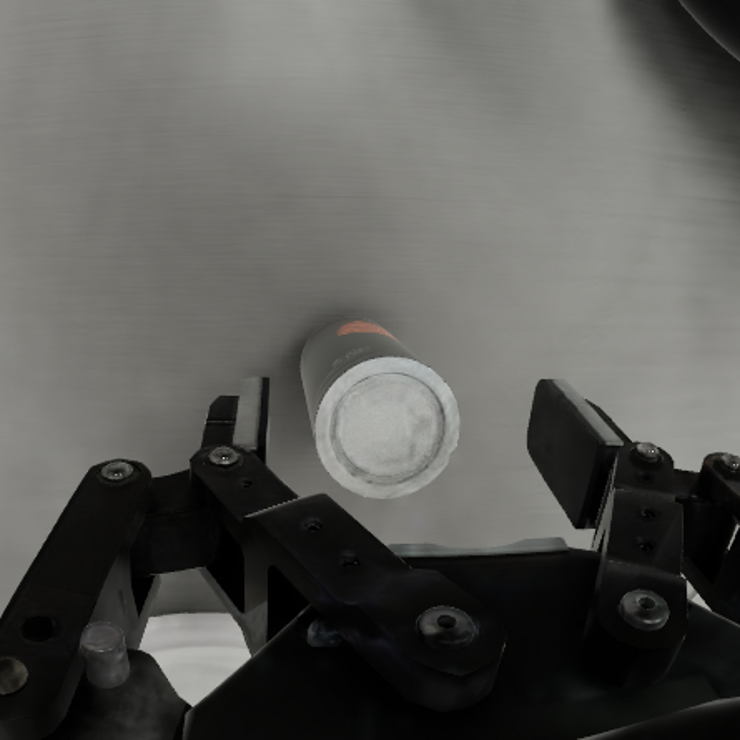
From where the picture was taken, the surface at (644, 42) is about 25.8cm away.
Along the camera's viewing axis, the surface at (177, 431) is 26.2cm out.
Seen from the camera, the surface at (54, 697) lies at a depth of 6.2cm.
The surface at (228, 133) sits 24.2cm from the camera.
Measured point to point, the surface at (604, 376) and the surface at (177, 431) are 18.7cm apart.
